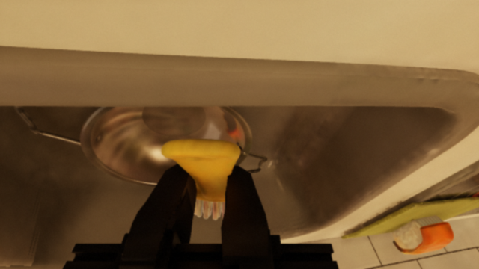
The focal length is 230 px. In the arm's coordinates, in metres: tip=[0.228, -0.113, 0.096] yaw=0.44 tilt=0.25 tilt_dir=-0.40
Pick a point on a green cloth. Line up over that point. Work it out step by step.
Green cloth: pixel (403, 214)
Going straight down, the gripper lands at: (205, 105)
Gap right in the picture ≈ 0.151 m
Gap up in the picture ≈ -0.083 m
Picture right, in the arm's axes = (cos(yaw), sin(yaw)) = (cos(0.44), sin(0.44)) = (0.905, 0.426)
Picture up, in the arm's axes = (-sin(yaw), cos(yaw)) = (-0.426, 0.905)
Move = gap right × picture right + gap up × picture up = 0.151 × (0.905, 0.426) + (-0.083) × (-0.426, 0.905) = (0.172, -0.011) m
Goal = tip + move = (0.228, -0.113) + (0.172, -0.011) = (0.400, -0.124) m
Distance to move = √(0.172² + (-0.011)²) = 0.172 m
Lined up already (within 0.02 m)? 0.172 ≥ 0.02, so no
